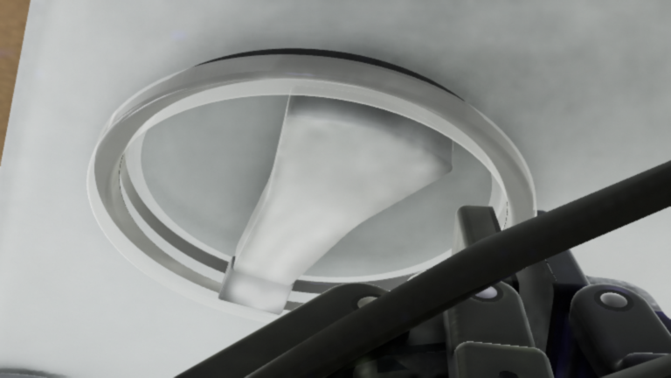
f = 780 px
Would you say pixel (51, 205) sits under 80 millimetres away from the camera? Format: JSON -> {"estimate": false}
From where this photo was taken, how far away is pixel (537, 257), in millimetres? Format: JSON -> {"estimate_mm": 81}
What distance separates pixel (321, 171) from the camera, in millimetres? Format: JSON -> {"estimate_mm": 149}
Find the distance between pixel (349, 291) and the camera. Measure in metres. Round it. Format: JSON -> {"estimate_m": 0.12}
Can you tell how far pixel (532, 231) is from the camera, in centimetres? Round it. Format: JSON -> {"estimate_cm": 8}
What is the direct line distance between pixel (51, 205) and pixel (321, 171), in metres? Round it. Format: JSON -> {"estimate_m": 0.09}
